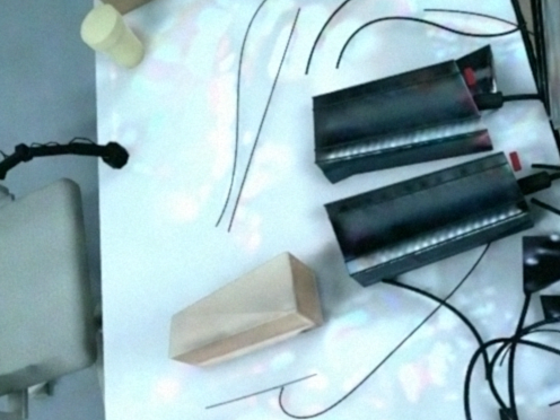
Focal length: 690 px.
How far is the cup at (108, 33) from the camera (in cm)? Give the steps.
Actual size ≈ 13.1 cm
Edges: (88, 13), (139, 64)
Apparent size = √((139 − 88)² + (64 − 13)²) = 72 px
Depth = focal length × actual size ÷ apparent size = 690 × 13.1 ÷ 72 = 125.5 cm
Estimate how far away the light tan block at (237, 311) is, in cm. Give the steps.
Actual size ≈ 21.3 cm
Edges: (169, 336), (315, 284)
Apparent size = √((315 − 169)² + (336 − 284)²) = 155 px
Depth = focal length × actual size ÷ apparent size = 690 × 21.3 ÷ 155 = 94.8 cm
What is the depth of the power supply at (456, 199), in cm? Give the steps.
Actual size ≈ 10.8 cm
Edges: (446, 167), (472, 248)
Apparent size = √((472 − 446)² + (248 − 167)²) = 85 px
Depth = focal length × actual size ÷ apparent size = 690 × 10.8 ÷ 85 = 87.7 cm
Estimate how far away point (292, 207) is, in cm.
102.7
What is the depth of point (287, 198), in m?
1.036
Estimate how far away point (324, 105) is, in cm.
97.8
